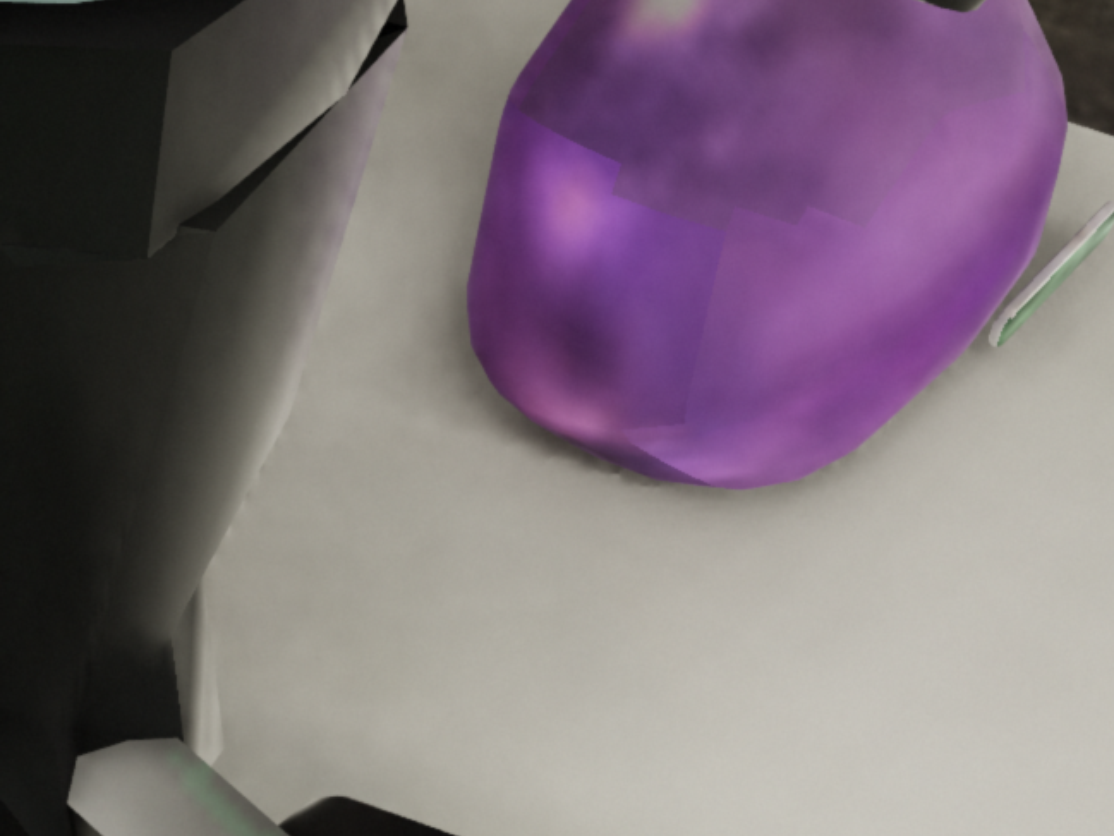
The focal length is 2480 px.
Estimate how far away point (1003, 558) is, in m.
0.310
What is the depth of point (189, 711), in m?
0.165
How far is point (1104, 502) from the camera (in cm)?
31.5
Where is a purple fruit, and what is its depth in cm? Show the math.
Location: (838, 224)
Edge pixels: (477, 233), (1041, 233)
Apparent size = 1041 - 477 = 564 px
True size ≈ 6.7 cm
Depth = focal length × true size / apparent size = 2480 × 6.7 / 564 = 29.5 cm
